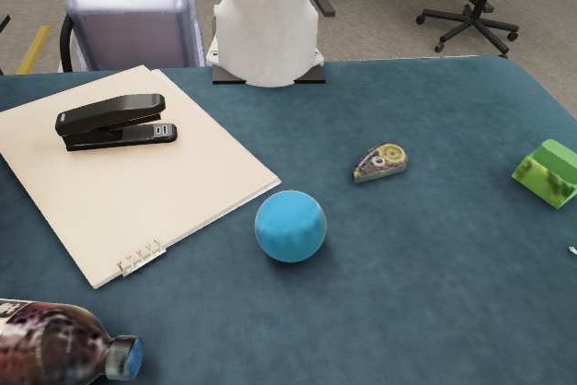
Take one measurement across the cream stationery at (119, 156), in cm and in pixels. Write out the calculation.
True span: about 22.1 cm
Edges: (37, 206), (201, 108)
Apparent span = sqrt((201 - 37)^2 + (206 - 108)^2) = 191 px
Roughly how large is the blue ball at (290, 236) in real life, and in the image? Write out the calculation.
True span: about 6.5 cm
Edges: (290, 190), (290, 262)
Apparent span = 262 - 190 = 72 px
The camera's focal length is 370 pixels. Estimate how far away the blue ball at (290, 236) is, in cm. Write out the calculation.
Depth = focal length * true span / apparent span = 370 * 6.5 / 72 = 33.4 cm
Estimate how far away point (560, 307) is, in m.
0.361
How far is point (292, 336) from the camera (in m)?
0.320
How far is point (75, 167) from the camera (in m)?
0.412
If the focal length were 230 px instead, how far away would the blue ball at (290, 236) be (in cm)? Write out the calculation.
Depth = focal length * true span / apparent span = 230 * 6.5 / 72 = 20.8 cm
